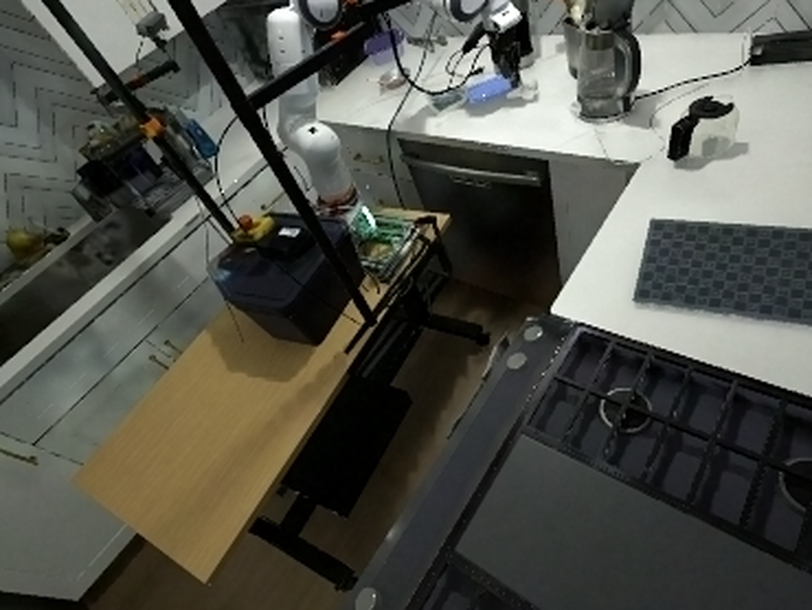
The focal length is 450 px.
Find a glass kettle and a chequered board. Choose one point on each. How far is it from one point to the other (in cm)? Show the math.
Glass kettle: pixel (609, 55), depth: about 114.0 cm
Chequered board: pixel (784, 286), depth: about 81.1 cm
Difference in the image plane: about 65.1 cm
Depth difference = 114.0 - 81.1 = 32.9 cm
Straight-line distance = sqrt(difference in the image plane^2 + depth difference^2) = sqrt(65.1^2 + 32.9^2) = 72.9 cm
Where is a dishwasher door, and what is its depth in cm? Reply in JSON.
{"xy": [486, 205], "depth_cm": 163.4}
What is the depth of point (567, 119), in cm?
132.9
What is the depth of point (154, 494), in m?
1.148
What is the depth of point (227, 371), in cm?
134.8
